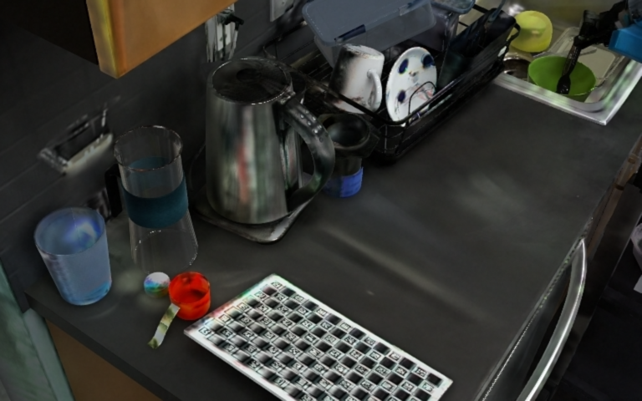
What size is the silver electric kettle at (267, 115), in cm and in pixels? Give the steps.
Real size ≈ 25.0 cm
Edge pixels: (265, 57), (273, 222)
Apparent size = √((273 − 265)² + (222 − 57)²) = 165 px
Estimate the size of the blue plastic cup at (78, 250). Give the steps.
Real size ≈ 14.1 cm
Edge pixels: (57, 208), (102, 298)
Apparent size = √((102 − 57)² + (298 − 208)²) = 101 px
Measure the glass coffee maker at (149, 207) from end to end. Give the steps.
Real size ≈ 21.6 cm
Edge pixels: (138, 127), (159, 272)
Apparent size = √((159 − 138)² + (272 − 127)²) = 147 px
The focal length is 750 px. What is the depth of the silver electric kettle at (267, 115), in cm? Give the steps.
Depth = focal length × real size / apparent size = 750 × 25.0 / 165 = 113.6 cm
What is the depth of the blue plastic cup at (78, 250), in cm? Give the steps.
Depth = focal length × real size / apparent size = 750 × 14.1 / 101 = 104.7 cm
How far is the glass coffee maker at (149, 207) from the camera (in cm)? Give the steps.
Depth = focal length × real size / apparent size = 750 × 21.6 / 147 = 110.2 cm
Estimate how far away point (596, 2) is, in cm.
180.3
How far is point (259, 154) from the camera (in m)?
1.070
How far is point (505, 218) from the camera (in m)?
1.217
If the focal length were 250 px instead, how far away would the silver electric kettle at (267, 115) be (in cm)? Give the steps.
Depth = focal length × real size / apparent size = 250 × 25.0 / 165 = 37.9 cm
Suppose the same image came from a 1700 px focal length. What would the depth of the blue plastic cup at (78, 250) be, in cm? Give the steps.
Depth = focal length × real size / apparent size = 1700 × 14.1 / 101 = 237.3 cm
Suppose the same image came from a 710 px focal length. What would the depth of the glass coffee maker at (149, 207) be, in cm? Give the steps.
Depth = focal length × real size / apparent size = 710 × 21.6 / 147 = 104.3 cm
